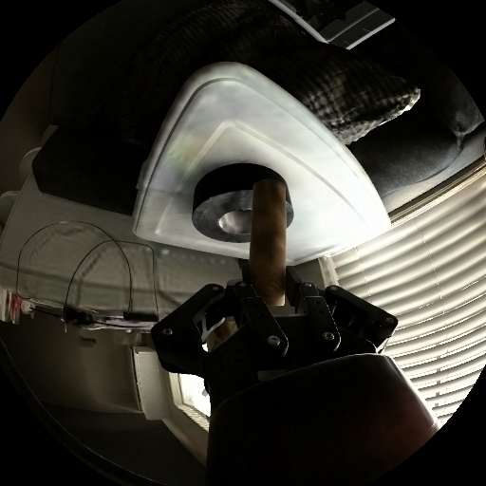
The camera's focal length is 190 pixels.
What's the remaining forward stroke to the white plastic lid at (205, 141), in inches?
=> 2.3 inches
The white plastic lid at (205, 141) — how much sideways and how much up or down to line up, in inches?
=> Left 2.5 inches, up 5.2 inches
